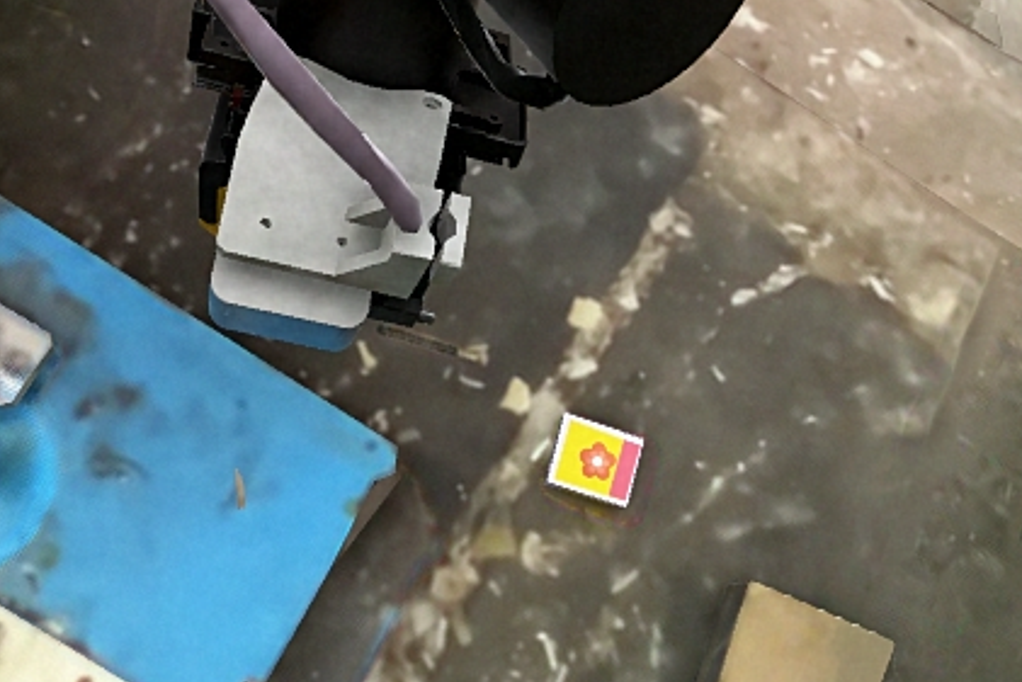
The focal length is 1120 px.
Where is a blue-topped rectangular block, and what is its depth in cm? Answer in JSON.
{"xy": [27, 421], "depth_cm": 37.1}
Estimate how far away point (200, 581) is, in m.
0.373
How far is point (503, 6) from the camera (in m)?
0.248
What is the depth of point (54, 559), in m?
0.368
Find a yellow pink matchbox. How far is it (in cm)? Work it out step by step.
Location: (600, 476)
Edge pixels: (553, 448), (633, 473)
Span in pixels = sqrt((633 - 553)^2 + (473 - 448)^2) = 84 px
Actual span ≈ 3.4 cm
Depth = focal length * actual span / span in pixels = 1120 * 3.4 / 84 = 45.3 cm
